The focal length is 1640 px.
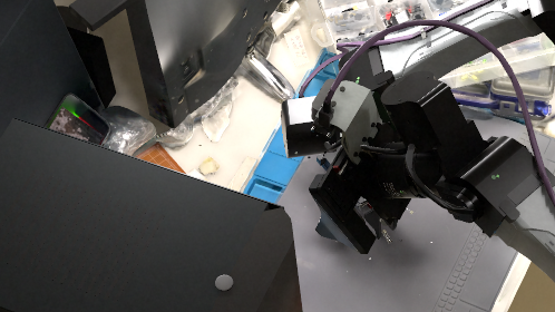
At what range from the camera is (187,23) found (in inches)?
80.39

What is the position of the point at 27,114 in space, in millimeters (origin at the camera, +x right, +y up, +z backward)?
(-312, 52, -2050)

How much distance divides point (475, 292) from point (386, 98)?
0.515 m

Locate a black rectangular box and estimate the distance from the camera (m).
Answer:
(106, 88), 2.206 m

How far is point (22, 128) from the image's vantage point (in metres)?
1.745

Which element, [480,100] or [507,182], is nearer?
[507,182]

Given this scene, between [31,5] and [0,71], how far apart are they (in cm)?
9.4

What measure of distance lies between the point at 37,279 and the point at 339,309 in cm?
50.1

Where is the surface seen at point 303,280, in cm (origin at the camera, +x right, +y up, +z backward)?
(3.3, -15.5, -204.3)

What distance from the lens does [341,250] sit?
6.785 ft

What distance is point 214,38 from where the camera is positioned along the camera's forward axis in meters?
2.096

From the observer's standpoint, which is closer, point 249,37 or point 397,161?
point 397,161

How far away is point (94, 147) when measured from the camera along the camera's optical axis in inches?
67.89

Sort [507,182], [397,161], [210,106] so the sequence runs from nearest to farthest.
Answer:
[507,182]
[397,161]
[210,106]

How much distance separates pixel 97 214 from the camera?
1.676 metres

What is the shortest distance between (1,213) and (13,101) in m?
0.358

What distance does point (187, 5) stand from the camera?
202.5 centimetres

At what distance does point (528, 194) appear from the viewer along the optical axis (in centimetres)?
152.2
